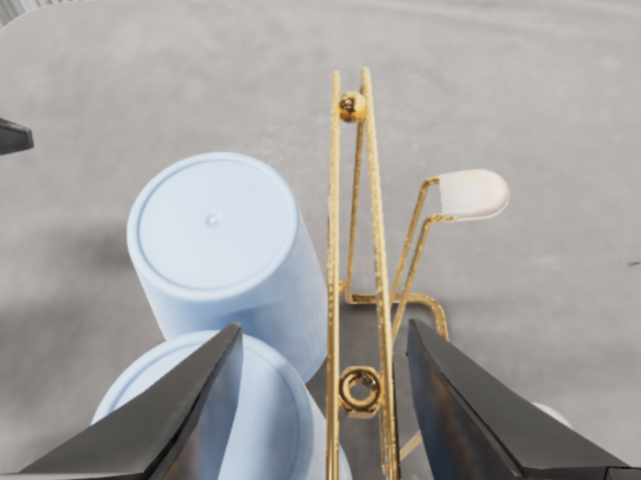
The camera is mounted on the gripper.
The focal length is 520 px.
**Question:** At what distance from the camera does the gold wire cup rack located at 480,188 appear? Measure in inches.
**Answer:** 7.1 in

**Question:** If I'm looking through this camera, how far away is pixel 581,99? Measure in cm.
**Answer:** 42.6 cm

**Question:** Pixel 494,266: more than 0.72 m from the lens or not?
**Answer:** no

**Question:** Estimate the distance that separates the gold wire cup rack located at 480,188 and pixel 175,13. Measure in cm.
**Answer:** 44.7 cm

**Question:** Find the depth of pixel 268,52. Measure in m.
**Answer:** 0.475 m

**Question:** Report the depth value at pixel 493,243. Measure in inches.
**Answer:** 13.5 in

